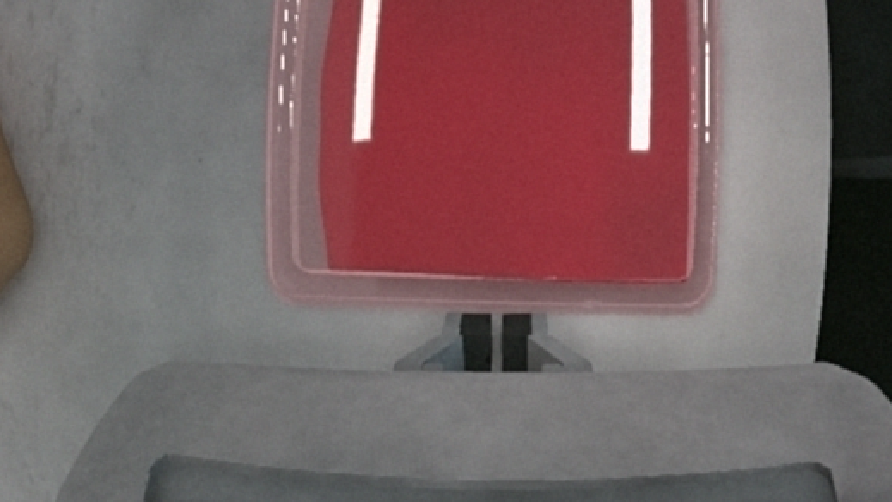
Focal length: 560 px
Query: By how much, and which way, is the red rectangular slab near (396,119) off to the side of the gripper (millimetres)?
Result: left by 32 millimetres
Query: By how much, and which way, is point (11,373) off to the side of the gripper (millimetres)?
Result: left by 271 millimetres
Query: By how much, and which way, is point (181,104) off to the side of the gripper (millimetres)?
Result: left by 131 millimetres
Query: By how much, and which way, is point (760,171) off to the side of the gripper (millimetres)?
Result: right by 99 millimetres
Query: Which vertical way does the arm shift, in its camera's picture, to aim straight at point (181,104)?
Result: up
